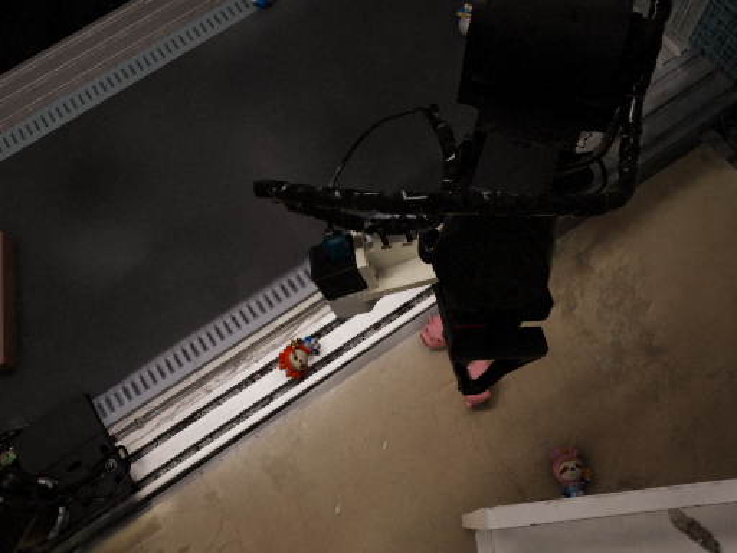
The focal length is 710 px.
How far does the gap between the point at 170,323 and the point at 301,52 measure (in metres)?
0.392

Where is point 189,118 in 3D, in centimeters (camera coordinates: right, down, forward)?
(-23.1, -20.3, 91.3)

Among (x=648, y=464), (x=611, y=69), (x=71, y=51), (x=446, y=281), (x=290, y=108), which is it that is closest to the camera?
(x=611, y=69)

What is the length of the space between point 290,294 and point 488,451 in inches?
11.06

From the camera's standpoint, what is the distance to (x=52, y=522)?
71.4cm

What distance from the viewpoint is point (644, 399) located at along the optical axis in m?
0.743

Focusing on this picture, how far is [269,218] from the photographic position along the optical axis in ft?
2.805

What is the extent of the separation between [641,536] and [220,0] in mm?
863

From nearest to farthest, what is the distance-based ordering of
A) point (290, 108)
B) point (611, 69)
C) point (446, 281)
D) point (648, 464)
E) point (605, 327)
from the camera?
point (611, 69) < point (446, 281) < point (648, 464) < point (605, 327) < point (290, 108)

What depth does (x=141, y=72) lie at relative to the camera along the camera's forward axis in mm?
944

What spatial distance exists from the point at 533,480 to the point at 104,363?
1.608 ft

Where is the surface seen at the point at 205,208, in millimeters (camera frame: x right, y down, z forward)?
(-200, -84, 867)

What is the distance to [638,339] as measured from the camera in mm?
765

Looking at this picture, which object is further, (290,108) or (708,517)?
(290,108)

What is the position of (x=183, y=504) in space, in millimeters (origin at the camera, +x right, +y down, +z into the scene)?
(-195, 241, 750)

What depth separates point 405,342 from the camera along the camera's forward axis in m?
0.789

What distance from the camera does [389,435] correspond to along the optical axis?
2.476 ft

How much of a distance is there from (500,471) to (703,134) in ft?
1.568

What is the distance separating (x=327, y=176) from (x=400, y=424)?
1.024ft

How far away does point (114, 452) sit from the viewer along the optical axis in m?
0.735

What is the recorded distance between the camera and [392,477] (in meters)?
0.739

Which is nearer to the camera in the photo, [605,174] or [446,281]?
[446,281]

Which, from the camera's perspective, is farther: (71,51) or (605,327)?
(71,51)
